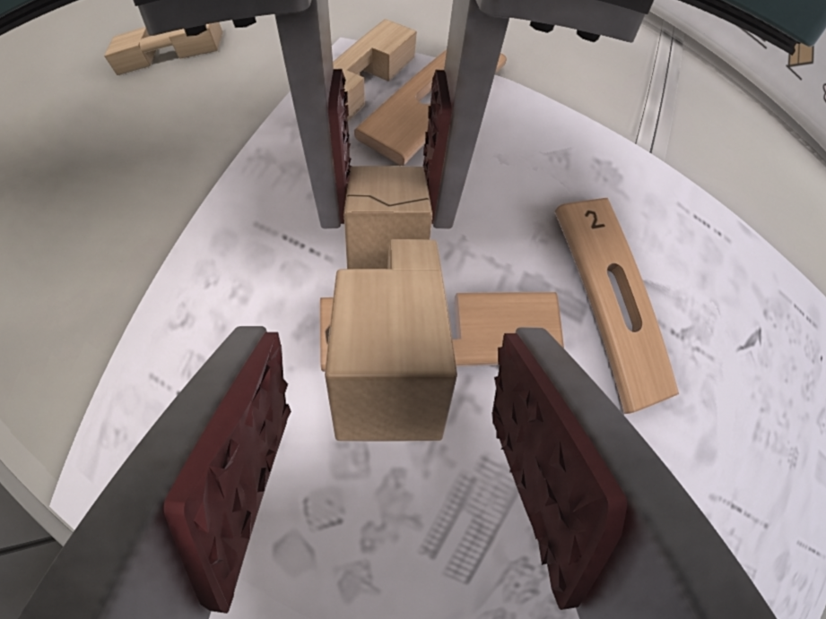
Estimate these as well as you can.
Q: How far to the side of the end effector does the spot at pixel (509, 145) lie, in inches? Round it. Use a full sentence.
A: In the left-right direction, the spot at pixel (509, 145) is displaced from the claw by 2 in to the right.
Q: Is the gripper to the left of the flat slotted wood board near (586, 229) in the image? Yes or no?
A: yes
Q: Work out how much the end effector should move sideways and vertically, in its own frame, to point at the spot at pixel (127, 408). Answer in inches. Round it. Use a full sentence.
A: To line the gripper up with the spot at pixel (127, 408) in its own frame, it should move 4 in to the left and 2 in down.
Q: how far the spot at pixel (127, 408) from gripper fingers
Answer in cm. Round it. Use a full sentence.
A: The spot at pixel (127, 408) is located 14 cm from the end effector's fingertips.
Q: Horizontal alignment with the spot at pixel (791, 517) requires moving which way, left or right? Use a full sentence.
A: In this image, the spot at pixel (791, 517) sits on the gripper's right.
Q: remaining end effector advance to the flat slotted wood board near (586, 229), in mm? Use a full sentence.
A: Along the tool axis, the flat slotted wood board near (586, 229) sits beyond the tool tip by 112 mm.
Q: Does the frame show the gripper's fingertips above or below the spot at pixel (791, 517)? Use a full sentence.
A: The gripper's fingertips appear above the spot at pixel (791, 517) in the frame.
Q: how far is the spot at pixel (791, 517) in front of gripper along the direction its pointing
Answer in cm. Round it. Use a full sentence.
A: The fingertips would draw level with the spot at pixel (791, 517) after a forward move of 4 cm.
